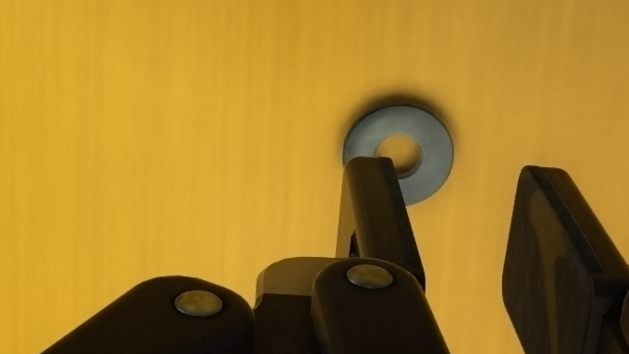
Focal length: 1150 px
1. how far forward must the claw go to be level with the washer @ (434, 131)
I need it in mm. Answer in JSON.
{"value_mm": 40}
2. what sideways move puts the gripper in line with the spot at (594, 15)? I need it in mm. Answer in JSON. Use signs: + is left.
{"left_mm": -32}
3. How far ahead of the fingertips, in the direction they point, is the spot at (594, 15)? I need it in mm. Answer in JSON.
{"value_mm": 43}
